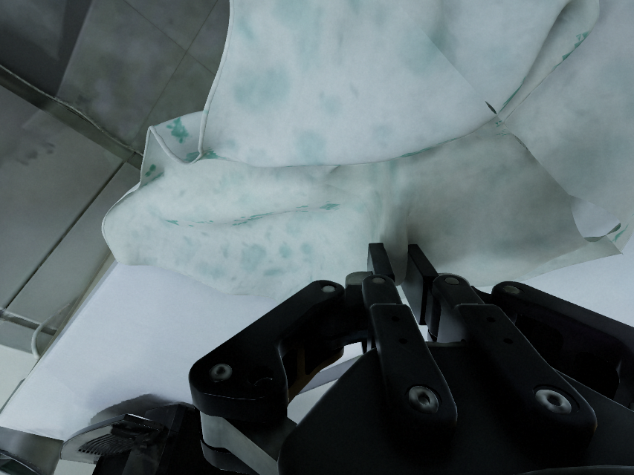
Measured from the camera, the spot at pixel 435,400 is 66mm away.
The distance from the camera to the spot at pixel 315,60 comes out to 128mm.
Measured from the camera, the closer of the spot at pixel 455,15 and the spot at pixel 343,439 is the spot at pixel 343,439.
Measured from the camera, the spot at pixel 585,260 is 205mm away.
